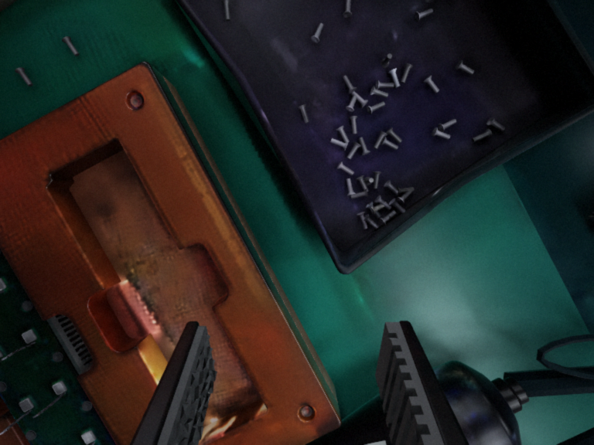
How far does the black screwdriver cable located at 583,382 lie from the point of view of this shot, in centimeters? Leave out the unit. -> 17.6
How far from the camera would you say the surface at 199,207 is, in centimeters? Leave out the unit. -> 17.0
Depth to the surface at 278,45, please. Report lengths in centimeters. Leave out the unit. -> 19.6
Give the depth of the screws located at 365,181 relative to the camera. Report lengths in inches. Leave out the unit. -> 7.9
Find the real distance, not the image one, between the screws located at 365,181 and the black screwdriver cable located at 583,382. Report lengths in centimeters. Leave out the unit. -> 16.4
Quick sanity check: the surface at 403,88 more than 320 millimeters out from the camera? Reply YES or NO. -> NO
